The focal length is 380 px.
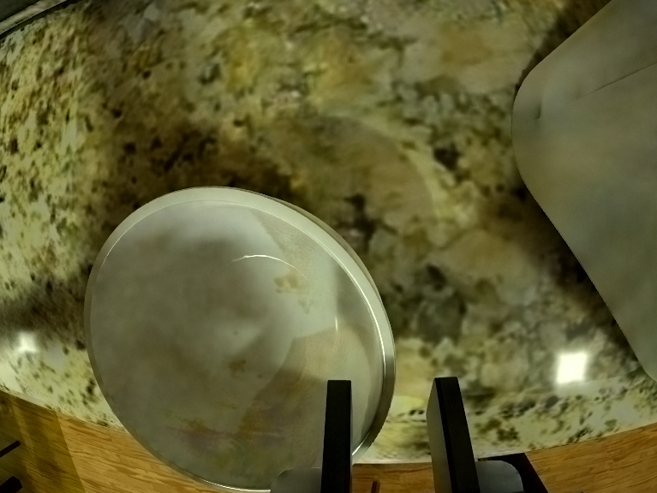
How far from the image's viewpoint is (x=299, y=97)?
155mm

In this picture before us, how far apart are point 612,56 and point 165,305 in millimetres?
177

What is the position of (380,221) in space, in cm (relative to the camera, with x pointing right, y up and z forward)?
(2.2, 1.0, 15.7)

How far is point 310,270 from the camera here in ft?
0.506

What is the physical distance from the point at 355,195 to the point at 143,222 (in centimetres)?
8.5

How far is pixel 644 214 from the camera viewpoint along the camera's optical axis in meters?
0.070

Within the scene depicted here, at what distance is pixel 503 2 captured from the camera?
139 mm

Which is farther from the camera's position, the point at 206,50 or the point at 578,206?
the point at 206,50

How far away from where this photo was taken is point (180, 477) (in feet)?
4.120

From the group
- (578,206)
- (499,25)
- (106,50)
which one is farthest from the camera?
(106,50)

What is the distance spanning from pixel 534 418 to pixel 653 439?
65.89 inches

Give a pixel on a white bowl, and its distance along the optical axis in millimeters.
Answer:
(196, 323), 163 millimeters

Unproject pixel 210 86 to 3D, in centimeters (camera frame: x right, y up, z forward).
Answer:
(-5.5, 7.3, 15.9)

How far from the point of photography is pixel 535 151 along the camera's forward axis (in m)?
0.113

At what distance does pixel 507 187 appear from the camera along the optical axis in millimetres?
149

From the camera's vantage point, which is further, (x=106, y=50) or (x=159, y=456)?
(x=106, y=50)

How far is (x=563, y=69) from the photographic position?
0.288 ft

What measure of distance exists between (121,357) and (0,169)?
0.167m
